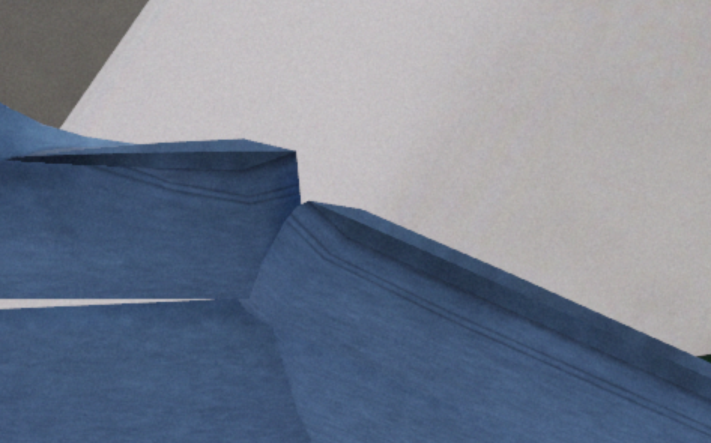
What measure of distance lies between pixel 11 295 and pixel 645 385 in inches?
3.94

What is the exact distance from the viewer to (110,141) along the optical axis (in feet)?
0.69

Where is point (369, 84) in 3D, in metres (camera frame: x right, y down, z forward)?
(0.005, -0.053, 0.700)

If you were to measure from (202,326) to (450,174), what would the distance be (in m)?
0.39

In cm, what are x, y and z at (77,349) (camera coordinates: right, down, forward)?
(-4.4, 2.0, 29.3)

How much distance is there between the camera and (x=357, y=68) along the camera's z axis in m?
0.71

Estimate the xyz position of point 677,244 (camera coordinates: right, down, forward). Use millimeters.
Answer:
(111, 8, 620)

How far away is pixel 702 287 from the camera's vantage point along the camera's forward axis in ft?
2.00

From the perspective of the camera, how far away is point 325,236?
218 mm

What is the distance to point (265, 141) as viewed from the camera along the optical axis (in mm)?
708

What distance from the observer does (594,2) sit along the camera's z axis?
0.68 metres

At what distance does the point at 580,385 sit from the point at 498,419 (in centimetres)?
4.5

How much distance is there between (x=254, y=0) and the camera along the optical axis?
0.74 m

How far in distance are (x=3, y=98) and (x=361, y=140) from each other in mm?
1183

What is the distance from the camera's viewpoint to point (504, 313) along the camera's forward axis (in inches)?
8.43

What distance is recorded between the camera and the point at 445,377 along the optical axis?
0.26m
